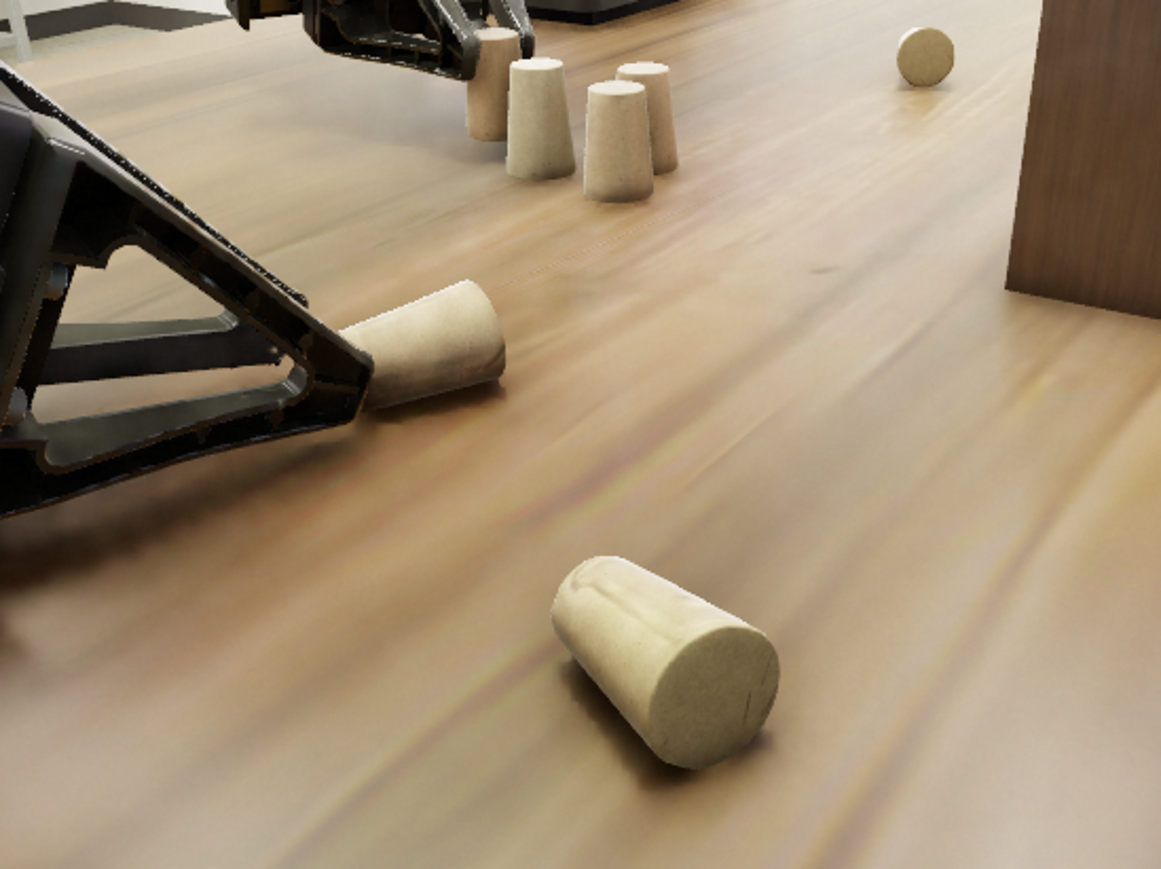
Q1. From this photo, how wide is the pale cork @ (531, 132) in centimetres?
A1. 1.9 cm.

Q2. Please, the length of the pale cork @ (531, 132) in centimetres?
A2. 3.5 cm.

